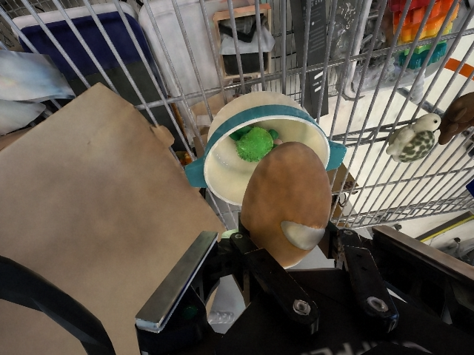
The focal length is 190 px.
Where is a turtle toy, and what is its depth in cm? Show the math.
Position in the image: (421, 139)
Opposite edges: (407, 125), (425, 156)
Apparent span = √((425 - 407)² + (156 - 125)²) = 36 px
True span ≈ 4.4 cm
Depth = focal length × true span / apparent span = 190 × 4.4 / 36 = 23.2 cm
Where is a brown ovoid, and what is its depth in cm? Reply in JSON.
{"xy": [295, 184], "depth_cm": 10.1}
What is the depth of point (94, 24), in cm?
43.6
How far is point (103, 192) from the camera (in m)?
0.173
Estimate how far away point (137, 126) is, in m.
0.198
